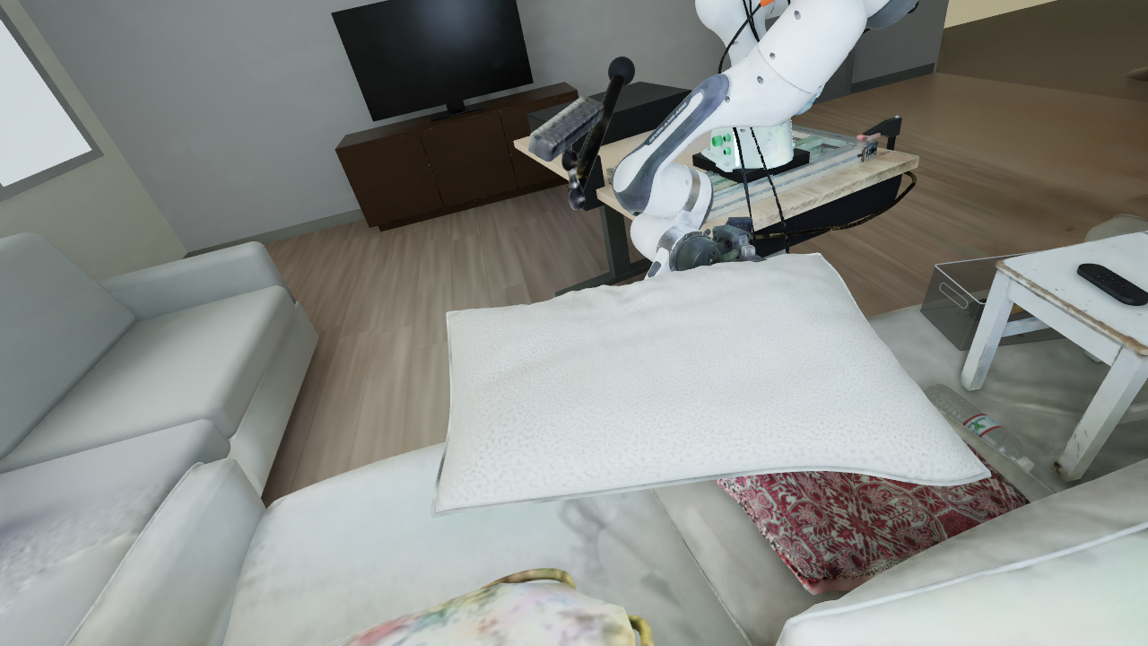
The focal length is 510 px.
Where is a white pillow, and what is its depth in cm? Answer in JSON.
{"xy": [750, 406], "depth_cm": 51.5}
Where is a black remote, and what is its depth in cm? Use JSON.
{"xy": [1117, 282], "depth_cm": 80.0}
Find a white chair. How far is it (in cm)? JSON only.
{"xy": [1081, 322], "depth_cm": 79.1}
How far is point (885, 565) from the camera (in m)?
0.702
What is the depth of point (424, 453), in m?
1.136
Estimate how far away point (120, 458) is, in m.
1.358
